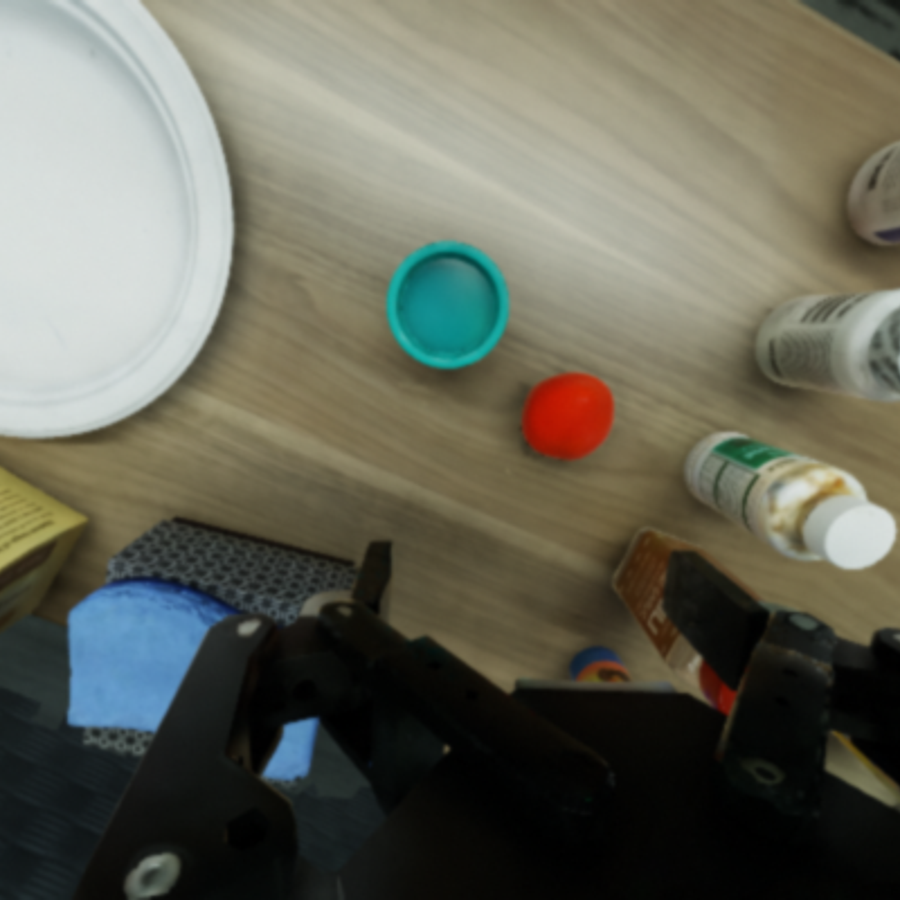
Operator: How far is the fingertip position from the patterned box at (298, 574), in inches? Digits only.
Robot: 5.5
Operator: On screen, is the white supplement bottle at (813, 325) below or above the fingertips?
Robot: Above.
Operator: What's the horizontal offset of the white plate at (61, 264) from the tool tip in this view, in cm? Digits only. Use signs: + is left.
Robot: +21.4
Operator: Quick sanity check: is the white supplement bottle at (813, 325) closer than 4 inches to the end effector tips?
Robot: No.
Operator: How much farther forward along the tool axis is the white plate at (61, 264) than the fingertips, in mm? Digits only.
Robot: 113
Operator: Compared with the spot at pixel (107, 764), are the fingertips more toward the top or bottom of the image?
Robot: Top.
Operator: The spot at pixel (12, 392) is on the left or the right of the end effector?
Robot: left
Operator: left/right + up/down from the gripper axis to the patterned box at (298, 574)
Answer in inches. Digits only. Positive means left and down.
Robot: [+3.9, +2.0]
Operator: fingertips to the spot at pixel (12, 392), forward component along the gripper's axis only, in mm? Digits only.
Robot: 100
